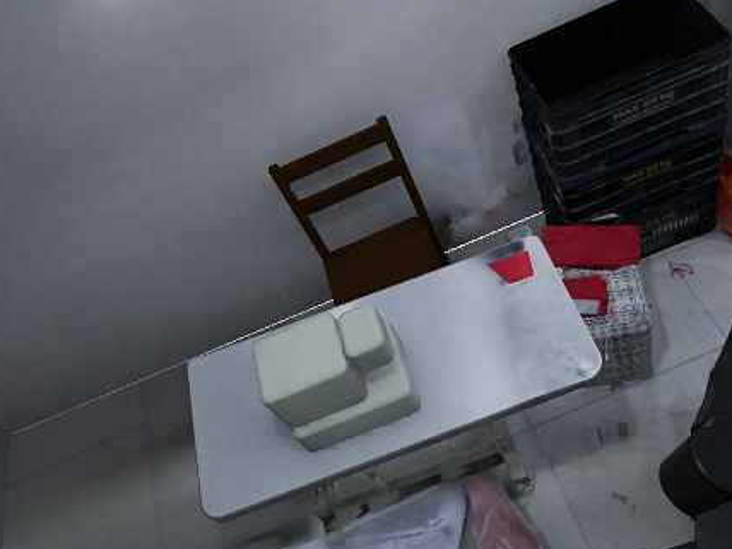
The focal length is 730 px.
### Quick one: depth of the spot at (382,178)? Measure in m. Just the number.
2.44

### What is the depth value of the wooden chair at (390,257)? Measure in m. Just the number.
2.55

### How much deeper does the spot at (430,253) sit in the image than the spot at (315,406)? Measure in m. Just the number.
0.79

